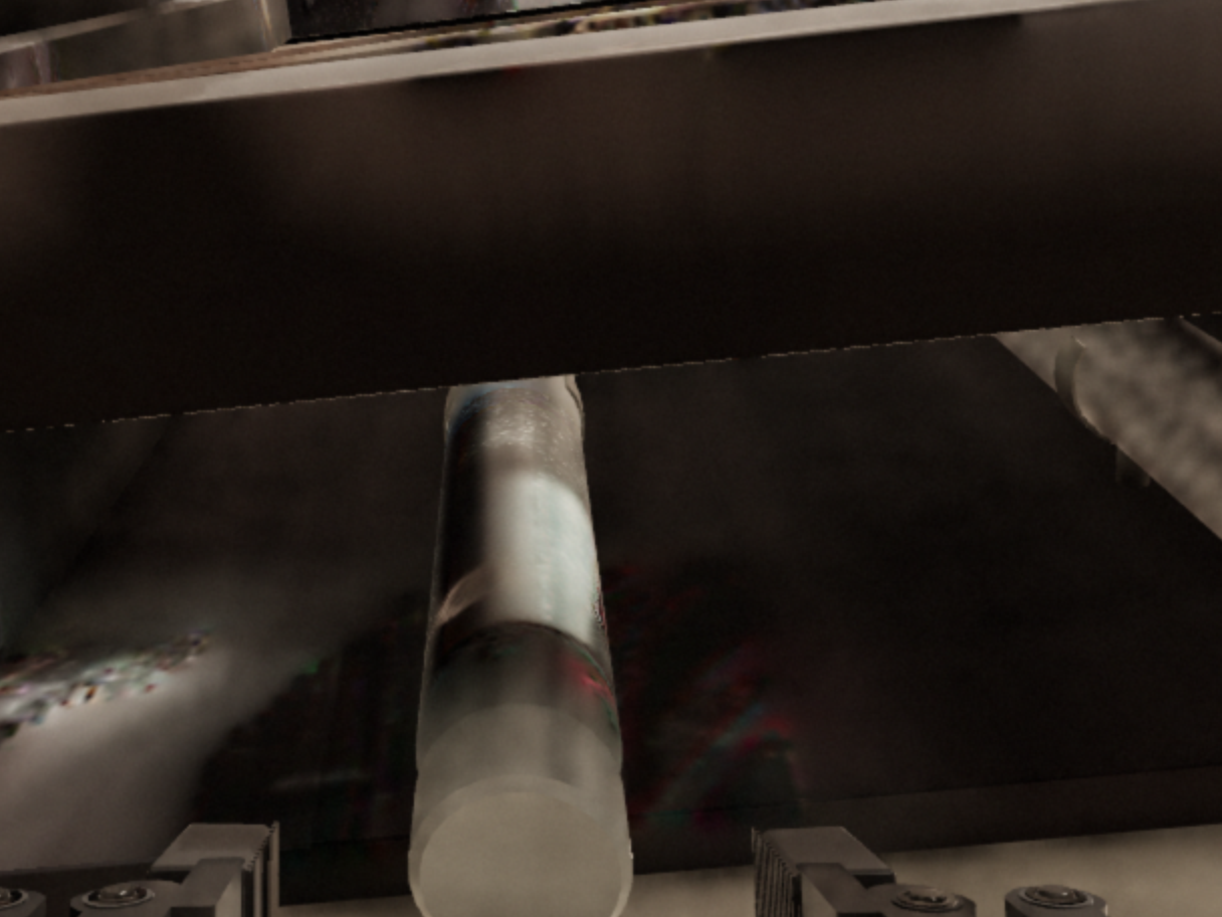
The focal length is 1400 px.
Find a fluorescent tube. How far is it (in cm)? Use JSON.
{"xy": [531, 761], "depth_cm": 15.1}
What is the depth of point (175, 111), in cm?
11.8
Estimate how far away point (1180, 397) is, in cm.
23.0
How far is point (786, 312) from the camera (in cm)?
12.2
